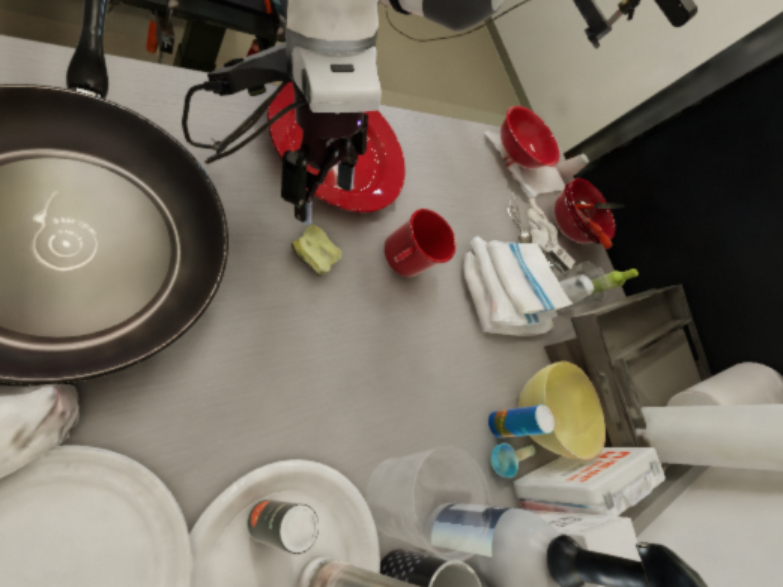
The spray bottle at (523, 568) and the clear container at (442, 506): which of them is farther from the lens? clear container
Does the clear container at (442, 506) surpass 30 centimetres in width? nope
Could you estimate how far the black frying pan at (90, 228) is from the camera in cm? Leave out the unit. 48
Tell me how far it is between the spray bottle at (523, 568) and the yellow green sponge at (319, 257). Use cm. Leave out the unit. 43
